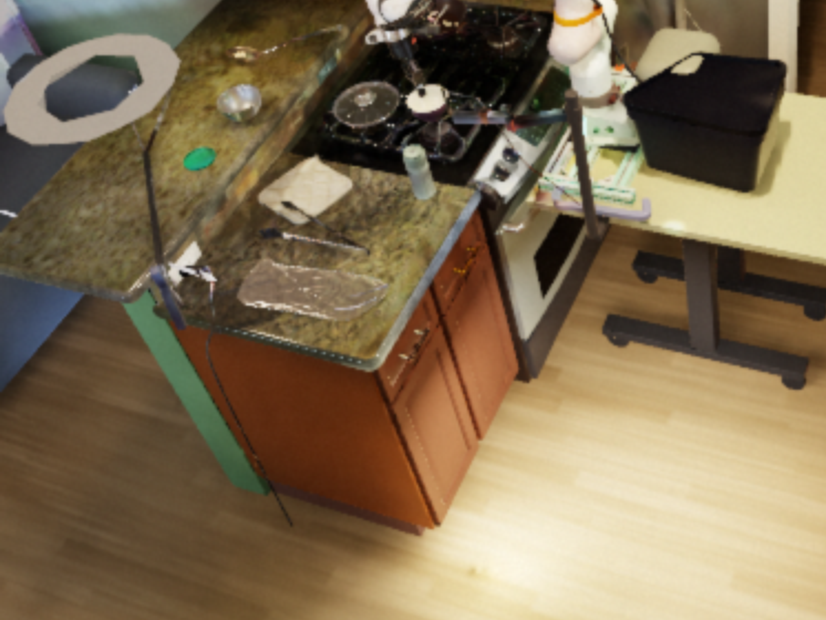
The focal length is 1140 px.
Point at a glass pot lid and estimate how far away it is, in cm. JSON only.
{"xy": [357, 107], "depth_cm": 319.7}
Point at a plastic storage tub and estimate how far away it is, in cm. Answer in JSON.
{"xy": [711, 153], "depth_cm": 297.1}
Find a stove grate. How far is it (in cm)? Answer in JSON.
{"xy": [528, 14], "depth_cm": 349.4}
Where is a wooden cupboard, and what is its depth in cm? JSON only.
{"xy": [468, 311], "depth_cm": 314.6}
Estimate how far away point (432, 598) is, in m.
3.20
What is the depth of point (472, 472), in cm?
347.8
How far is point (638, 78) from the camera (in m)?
3.09
